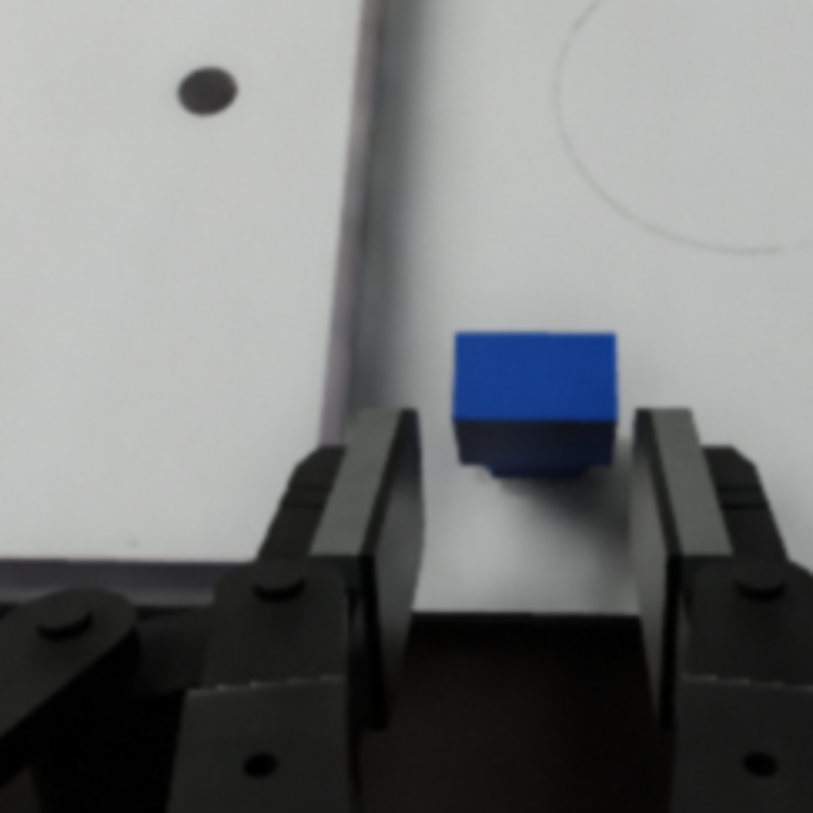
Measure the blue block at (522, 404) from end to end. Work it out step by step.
Actual size: about 2.1 cm
Edges: (451, 404), (618, 404)
Size in the image = 618 - 451 = 167 px
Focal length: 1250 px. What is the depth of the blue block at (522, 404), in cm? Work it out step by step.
Depth = focal length * actual size / size in the image = 1250 * 2.1 / 167 = 15.7 cm
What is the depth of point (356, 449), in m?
0.143
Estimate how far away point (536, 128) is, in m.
0.205
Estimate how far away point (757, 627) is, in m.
0.111
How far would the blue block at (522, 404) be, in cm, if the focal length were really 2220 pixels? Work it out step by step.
Depth = focal length * actual size / size in the image = 2220 * 2.1 / 167 = 27.9 cm
